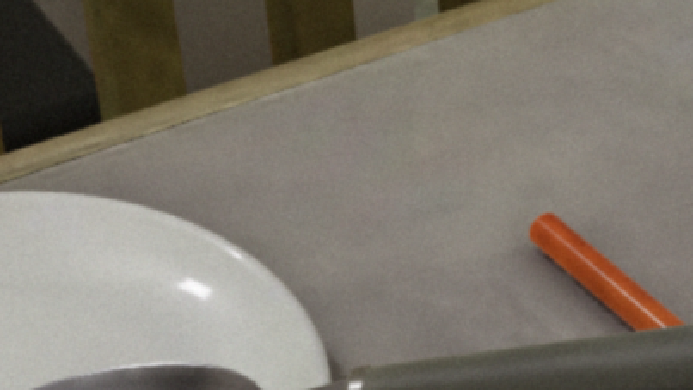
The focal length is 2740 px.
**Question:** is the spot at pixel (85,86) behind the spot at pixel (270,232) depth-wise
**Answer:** yes

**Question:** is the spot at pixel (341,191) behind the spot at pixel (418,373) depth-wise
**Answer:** yes

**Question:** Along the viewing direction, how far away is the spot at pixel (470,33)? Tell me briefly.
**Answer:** It's roughly 28.3 inches from the lens.

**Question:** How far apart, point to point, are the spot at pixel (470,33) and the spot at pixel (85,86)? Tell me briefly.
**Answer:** Around 20.8 inches.

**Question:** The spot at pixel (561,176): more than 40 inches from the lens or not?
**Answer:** no

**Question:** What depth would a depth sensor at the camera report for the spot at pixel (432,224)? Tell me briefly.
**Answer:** 25.7 inches or so.

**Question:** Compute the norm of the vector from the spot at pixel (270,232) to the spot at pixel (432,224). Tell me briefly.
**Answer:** Around 1.5 inches.

